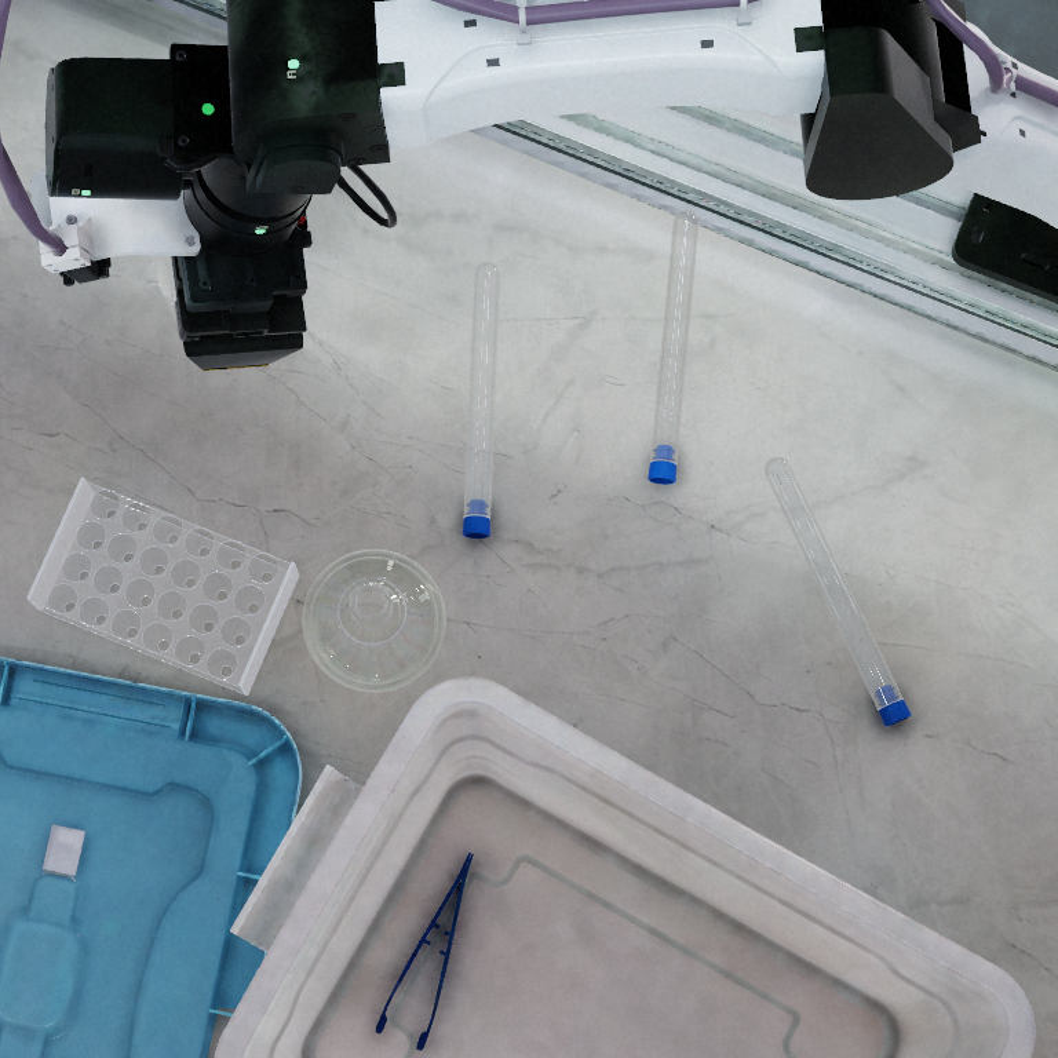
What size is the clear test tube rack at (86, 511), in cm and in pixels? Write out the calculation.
Real size ≈ 13.5 cm
Edge pixels: (53, 540), (275, 631)
Apparent size = √((275 − 53)² + (631 − 540)²) = 240 px
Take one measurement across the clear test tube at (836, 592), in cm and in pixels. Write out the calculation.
Real size ≈ 15.1 cm
Edge pixels: (771, 457), (890, 703)
Apparent size = √((890 − 771)² + (703 − 457)²) = 273 px
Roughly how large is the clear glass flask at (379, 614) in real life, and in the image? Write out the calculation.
Real size ≈ 7.7 cm
Edge pixels: (323, 670), (424, 570)
Apparent size = √((424 − 323)² + (670 − 570)²) = 142 px
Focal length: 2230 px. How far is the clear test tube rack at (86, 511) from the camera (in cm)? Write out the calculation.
Depth = focal length × real size ÷ apparent size = 2230 × 13.5 ÷ 240 = 125.4 cm
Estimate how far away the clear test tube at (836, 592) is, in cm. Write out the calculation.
Depth = focal length × real size ÷ apparent size = 2230 × 15.1 ÷ 273 = 123.3 cm
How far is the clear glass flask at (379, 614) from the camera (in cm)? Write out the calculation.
Depth = focal length × real size ÷ apparent size = 2230 × 7.7 ÷ 142 = 120.9 cm
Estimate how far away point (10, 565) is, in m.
1.270
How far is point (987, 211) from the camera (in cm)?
127.9
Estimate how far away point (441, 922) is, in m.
1.214
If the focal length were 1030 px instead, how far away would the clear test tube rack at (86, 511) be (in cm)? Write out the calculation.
Depth = focal length × real size ÷ apparent size = 1030 × 13.5 ÷ 240 = 57.9 cm
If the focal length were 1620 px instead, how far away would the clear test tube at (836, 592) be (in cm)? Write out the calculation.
Depth = focal length × real size ÷ apparent size = 1620 × 15.1 ÷ 273 = 89.6 cm
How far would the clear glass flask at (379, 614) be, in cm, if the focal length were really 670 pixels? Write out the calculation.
Depth = focal length × real size ÷ apparent size = 670 × 7.7 ÷ 142 = 36.3 cm
